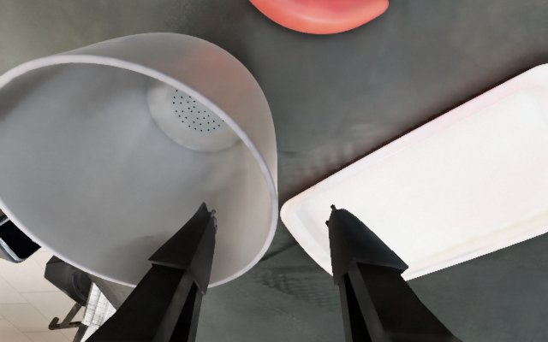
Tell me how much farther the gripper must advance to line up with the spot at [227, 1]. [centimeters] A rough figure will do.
11 centimeters.
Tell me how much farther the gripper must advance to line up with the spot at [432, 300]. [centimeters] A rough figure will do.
10 centimeters.
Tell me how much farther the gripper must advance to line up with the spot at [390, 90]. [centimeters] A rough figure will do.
10 centimeters.
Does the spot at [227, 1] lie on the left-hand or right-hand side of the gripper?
Left.
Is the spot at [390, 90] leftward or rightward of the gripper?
Right.
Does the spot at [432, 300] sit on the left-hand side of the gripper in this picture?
No.
